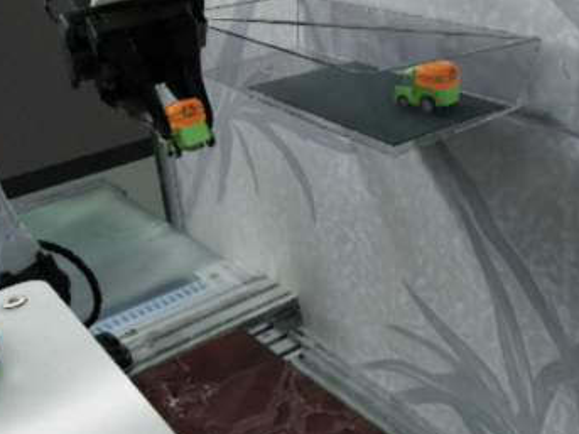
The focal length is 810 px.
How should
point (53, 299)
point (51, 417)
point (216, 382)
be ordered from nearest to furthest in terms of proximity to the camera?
point (51, 417), point (53, 299), point (216, 382)

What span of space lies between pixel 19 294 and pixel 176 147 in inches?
7.03

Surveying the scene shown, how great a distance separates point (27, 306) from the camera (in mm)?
405

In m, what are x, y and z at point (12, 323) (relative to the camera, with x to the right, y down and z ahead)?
(-0.126, 0.048, 0.392)

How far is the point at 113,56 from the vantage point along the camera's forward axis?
1.837ft

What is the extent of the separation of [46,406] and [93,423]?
1.00 inches

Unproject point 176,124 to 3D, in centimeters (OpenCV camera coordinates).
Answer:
(-7.6, -6.3, 55.6)

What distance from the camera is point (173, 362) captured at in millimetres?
968

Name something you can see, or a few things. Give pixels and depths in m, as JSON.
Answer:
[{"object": "green toy car", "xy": [184, 122], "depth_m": 0.556}, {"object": "clear plastic tray", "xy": [299, 56], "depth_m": 0.596}]

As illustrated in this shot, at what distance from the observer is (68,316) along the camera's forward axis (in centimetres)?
39.1

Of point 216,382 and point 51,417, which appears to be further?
point 216,382

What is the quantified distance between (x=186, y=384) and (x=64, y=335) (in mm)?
565

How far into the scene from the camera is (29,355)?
0.365 metres

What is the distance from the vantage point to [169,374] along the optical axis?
94.8 centimetres

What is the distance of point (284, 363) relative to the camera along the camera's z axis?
36.83 inches

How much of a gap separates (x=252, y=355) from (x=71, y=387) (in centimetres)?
62.8

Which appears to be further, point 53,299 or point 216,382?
point 216,382

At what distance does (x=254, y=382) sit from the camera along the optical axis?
2.992ft
